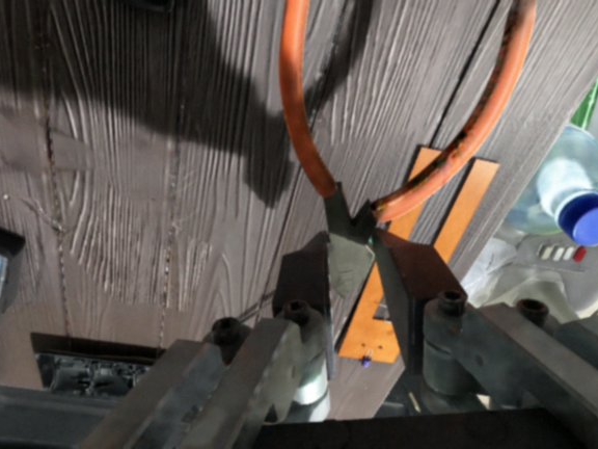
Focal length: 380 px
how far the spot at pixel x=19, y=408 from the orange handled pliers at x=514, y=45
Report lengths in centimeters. It's about 68.0 cm.
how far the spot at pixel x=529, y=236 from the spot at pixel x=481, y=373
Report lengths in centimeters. It's about 57.8 cm.
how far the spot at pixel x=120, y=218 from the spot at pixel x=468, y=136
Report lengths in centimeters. It's about 16.8 cm.
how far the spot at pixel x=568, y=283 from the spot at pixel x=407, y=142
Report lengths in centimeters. It's about 58.3 cm.
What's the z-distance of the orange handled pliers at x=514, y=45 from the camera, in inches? It's about 3.8 in away.
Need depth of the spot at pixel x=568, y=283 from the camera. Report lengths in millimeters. About 589 mm from the camera.
